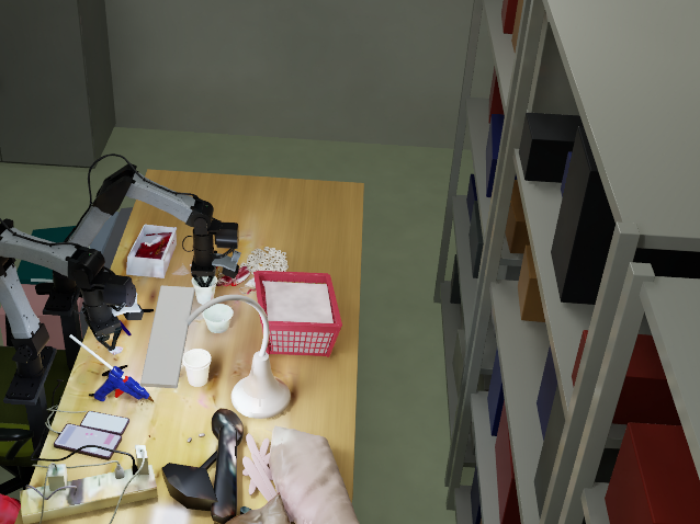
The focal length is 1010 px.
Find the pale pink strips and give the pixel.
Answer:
(258, 476)

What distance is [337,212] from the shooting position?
11.075 ft

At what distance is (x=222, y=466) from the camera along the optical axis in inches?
94.37

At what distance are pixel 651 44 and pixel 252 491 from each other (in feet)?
4.378

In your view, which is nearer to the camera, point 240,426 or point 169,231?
point 240,426

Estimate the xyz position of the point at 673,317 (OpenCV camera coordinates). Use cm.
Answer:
(42.2, 7.2, 131.2)

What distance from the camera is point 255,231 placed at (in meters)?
3.255

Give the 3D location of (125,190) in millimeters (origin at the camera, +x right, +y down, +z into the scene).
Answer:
(-599, -192, 2682)

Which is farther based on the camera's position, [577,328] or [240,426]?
[240,426]

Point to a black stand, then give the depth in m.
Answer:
(184, 482), 2.337 m

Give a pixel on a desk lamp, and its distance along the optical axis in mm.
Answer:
[259, 402], 2570 mm

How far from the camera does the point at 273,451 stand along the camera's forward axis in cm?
243.0

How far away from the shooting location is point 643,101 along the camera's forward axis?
1818 millimetres

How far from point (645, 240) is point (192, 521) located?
1309 millimetres

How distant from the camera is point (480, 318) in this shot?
9.295 ft

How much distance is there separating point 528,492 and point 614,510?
2.065 ft

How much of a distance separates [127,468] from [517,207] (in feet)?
4.201

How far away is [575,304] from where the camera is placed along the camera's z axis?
2.010 m

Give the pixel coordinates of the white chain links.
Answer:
(262, 255)

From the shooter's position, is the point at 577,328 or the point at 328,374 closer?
the point at 577,328

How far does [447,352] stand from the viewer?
3788 millimetres
